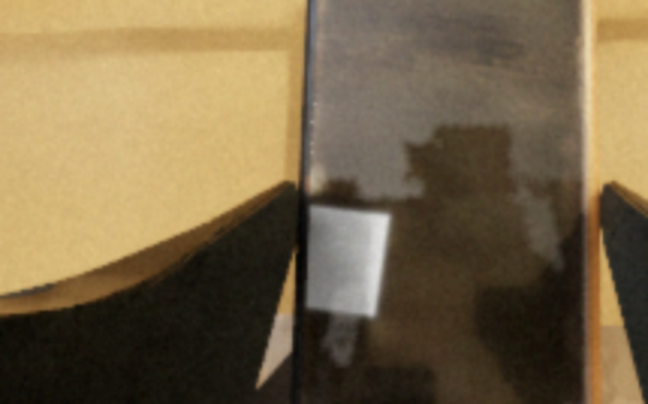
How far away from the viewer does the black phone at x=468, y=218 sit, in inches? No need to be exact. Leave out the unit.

6

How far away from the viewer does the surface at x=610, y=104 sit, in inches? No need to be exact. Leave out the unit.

8

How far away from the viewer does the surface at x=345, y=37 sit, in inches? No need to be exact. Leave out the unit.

6

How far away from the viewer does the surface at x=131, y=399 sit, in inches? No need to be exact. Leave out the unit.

4

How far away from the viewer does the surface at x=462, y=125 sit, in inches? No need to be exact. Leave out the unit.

6

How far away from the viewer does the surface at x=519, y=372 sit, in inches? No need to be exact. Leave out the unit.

6

